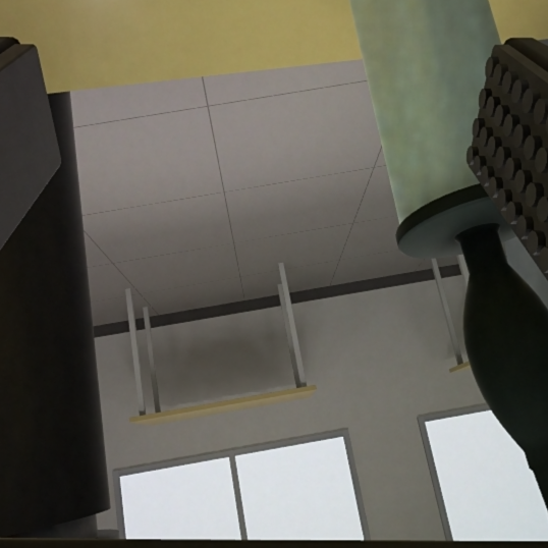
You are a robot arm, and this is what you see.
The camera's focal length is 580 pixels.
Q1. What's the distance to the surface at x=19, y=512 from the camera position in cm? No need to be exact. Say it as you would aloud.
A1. thirty-two centimetres

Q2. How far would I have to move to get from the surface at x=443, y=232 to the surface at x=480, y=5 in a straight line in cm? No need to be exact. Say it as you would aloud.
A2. eight centimetres

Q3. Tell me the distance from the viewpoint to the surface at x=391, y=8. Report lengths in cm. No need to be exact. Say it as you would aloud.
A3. twenty-one centimetres

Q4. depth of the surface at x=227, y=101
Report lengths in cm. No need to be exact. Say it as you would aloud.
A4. one hundred sixty-nine centimetres

